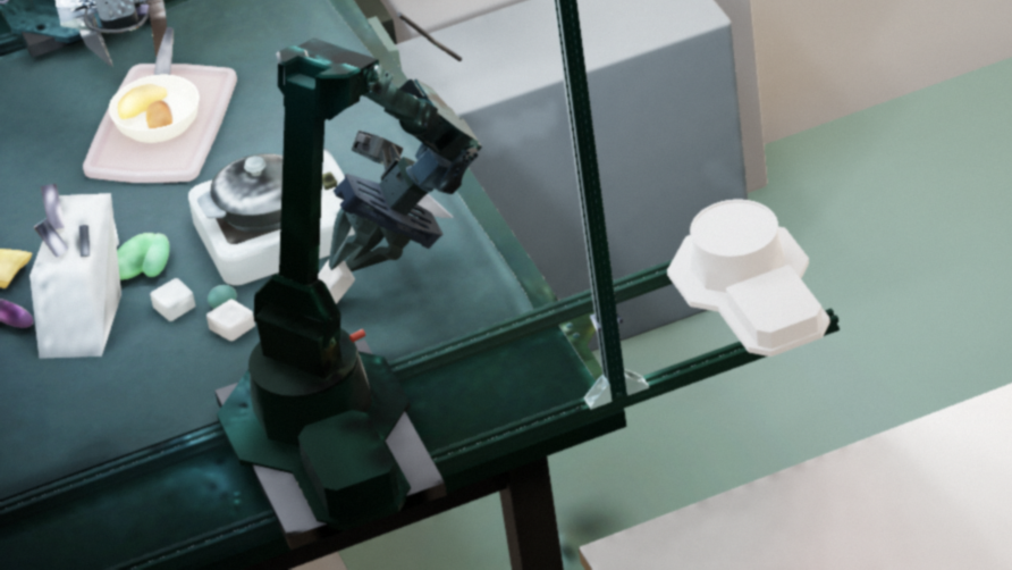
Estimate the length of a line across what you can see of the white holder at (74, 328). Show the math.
Real span: about 19.3 cm
Edge pixels: (66, 195), (82, 356)
Apparent span = sqrt((82 - 66)^2 + (356 - 195)^2) = 162 px
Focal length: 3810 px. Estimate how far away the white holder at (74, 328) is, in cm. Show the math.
Distance from the camera = focal length * real span / apparent span = 3810 * 19.3 / 162 = 453.9 cm
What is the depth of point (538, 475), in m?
4.35
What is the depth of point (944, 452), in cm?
425.4
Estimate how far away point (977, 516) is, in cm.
417.0
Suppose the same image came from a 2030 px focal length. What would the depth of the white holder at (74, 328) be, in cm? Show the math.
Distance from the camera = focal length * real span / apparent span = 2030 * 19.3 / 162 = 241.8 cm
